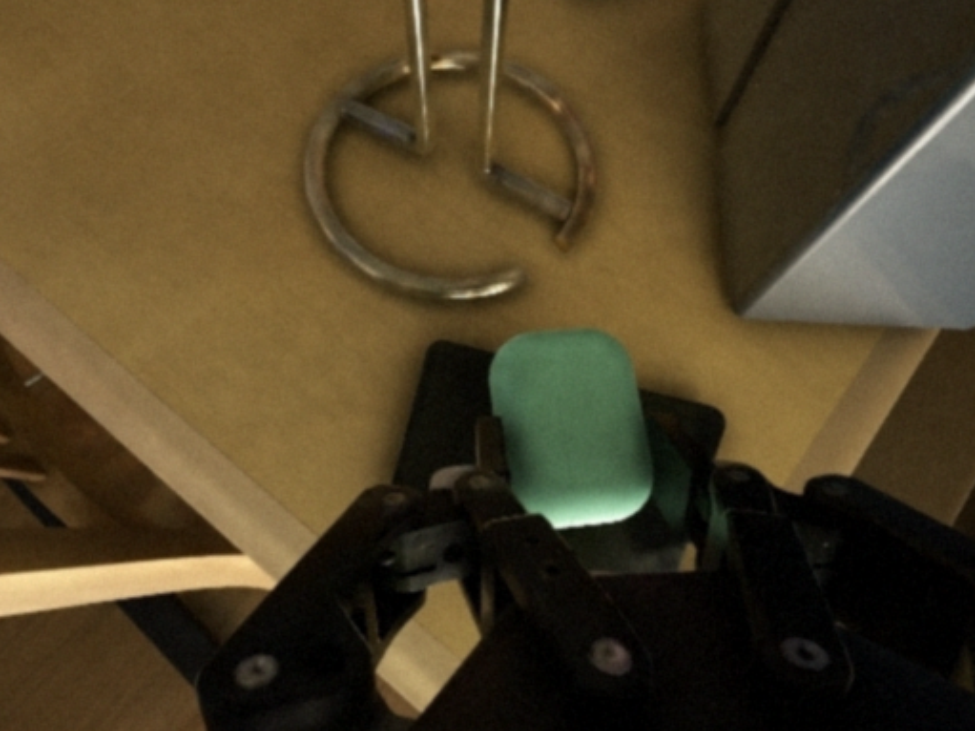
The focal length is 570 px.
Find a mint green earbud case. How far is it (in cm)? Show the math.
Pixel: (567, 417)
Edge pixels: (551, 330), (590, 524)
Apparent span = √((590 − 551)² + (524 − 330)²) = 198 px
Actual span ≈ 5.8 cm
Depth = focal length × actual span / apparent span = 570 × 5.8 / 198 = 16.7 cm
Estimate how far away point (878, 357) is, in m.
0.249
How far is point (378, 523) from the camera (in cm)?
11.1
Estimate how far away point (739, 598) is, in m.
0.088
